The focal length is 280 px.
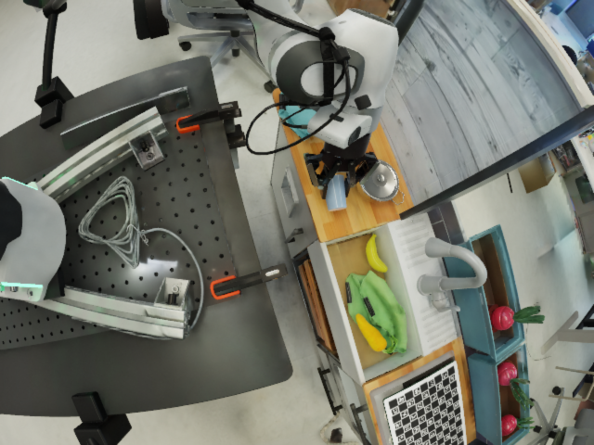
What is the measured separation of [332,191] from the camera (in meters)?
0.550

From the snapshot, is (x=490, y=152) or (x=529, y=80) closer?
(x=529, y=80)

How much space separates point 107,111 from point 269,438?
126.0cm

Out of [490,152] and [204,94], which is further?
[204,94]

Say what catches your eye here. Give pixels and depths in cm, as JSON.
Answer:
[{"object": "orange-yellow toy vegetable", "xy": [372, 336], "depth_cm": 59.3}, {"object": "grey faucet", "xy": [432, 246], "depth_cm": 45.6}, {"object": "checkered marker board", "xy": [429, 423], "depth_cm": 47.9}, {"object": "light blue cup", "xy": [334, 201], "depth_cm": 54.9}]

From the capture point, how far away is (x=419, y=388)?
49.5cm

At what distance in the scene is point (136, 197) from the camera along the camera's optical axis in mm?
387

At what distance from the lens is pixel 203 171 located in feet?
1.349

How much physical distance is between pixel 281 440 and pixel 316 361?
0.404 metres

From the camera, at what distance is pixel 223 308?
1.261ft

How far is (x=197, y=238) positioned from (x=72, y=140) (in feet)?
1.051

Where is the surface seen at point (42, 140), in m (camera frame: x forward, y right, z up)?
(0.392, -0.515, 0.166)

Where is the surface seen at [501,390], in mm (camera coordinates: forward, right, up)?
(454, 475, -391)

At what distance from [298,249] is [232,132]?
0.486m

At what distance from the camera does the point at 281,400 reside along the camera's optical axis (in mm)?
1000

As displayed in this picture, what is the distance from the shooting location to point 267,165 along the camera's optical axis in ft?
3.983

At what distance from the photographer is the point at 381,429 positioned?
0.494 meters
